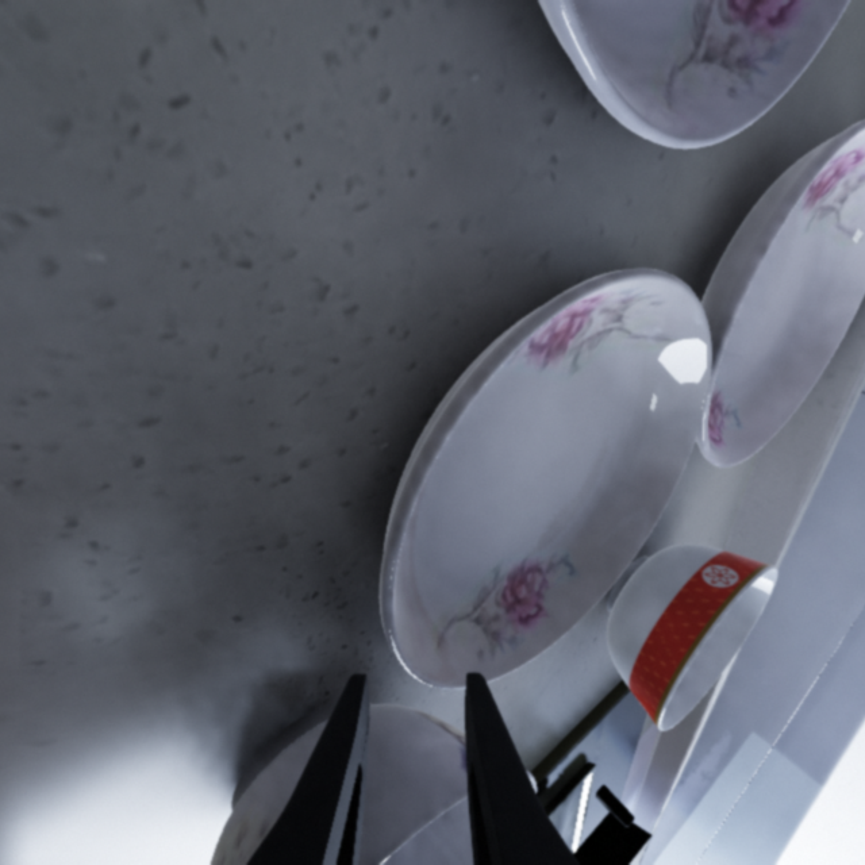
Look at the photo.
How far forward must the end effector still travel before its fingertips come level with the white flower plate at 458,572?
Options: 6.4 cm | 4.0 cm
6.4 cm
Which is nearer to the fingers' tips: the spot at pixel 80,166 or the black kitchen equipment at 625,842?
Options: the black kitchen equipment at 625,842 | the spot at pixel 80,166
the spot at pixel 80,166
What's the camera's distance to the spot at pixel 219,480?
Options: 11.6 cm | 25.1 cm | 54.2 cm
11.6 cm
Determine if the end effector, advanced 2 cm along its pointing direction, would still be short of the spot at pixel 373,485.
Options: Yes | No
Yes
You're looking through the wrist camera. How would you move to aim straight at the spot at pixel 373,485?
1.3 cm to the left, 1.7 cm up.
Please tell me how far I should go up or down in the gripper frame to center on the spot at pixel 219,480.
Options: 3.6 cm down | 3.6 cm up
3.6 cm up
Is the white flower plate at 458,572 on the gripper's right or left side?
Options: left | right
right
What's the left-right separation from the fingertips to the spot at pixel 219,480?
Options: 4.6 cm to the left | 4.6 cm to the right
4.6 cm to the left
